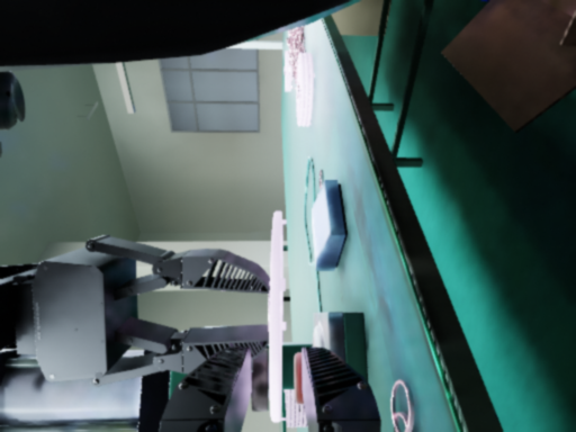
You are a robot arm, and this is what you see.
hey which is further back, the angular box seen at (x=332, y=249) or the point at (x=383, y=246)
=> The angular box seen at (x=332, y=249).
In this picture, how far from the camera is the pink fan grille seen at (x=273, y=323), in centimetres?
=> 20.3 centimetres.
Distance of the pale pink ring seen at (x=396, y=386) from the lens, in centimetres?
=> 24.8 centimetres.
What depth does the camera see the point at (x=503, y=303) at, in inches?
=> 53.8 inches.
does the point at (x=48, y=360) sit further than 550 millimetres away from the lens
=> No.
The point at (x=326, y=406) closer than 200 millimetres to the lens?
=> Yes.
